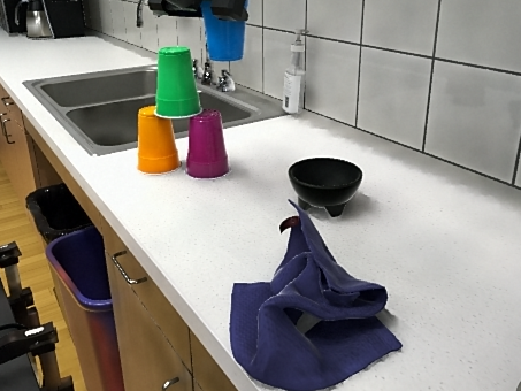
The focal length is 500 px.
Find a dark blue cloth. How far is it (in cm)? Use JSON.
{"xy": [278, 366], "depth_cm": 48.1}
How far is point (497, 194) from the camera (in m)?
0.873
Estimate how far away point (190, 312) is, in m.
0.606
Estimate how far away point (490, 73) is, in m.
0.889
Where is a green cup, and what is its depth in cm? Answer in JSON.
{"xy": [185, 94], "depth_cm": 90.6}
